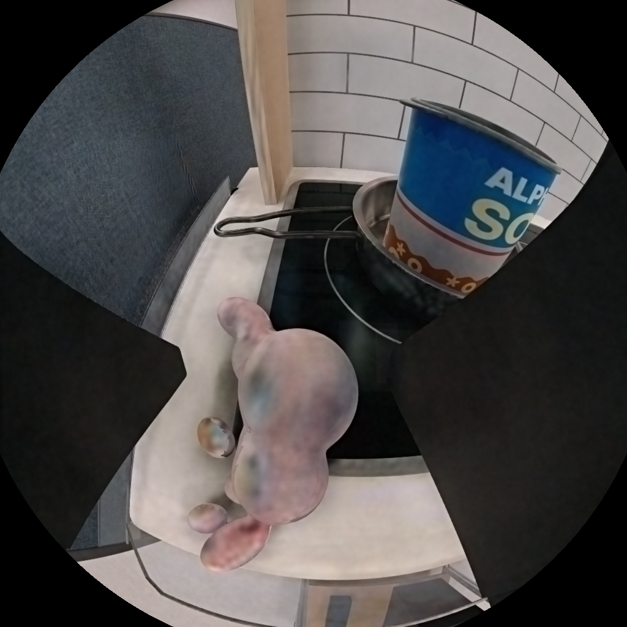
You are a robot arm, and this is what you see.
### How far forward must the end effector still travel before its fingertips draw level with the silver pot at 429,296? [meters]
about 0.019 m

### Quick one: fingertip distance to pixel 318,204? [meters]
about 0.120 m

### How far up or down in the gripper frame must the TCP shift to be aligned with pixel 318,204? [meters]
up: 0.057 m

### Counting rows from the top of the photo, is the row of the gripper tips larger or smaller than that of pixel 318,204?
larger

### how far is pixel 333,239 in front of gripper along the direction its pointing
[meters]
about 0.074 m

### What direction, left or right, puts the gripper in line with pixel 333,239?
right

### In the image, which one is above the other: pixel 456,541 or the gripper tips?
the gripper tips

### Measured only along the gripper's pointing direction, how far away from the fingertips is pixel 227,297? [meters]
about 0.048 m

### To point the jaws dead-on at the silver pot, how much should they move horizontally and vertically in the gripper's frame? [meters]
right: 0.055 m; up: 0.017 m

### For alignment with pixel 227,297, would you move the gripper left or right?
left

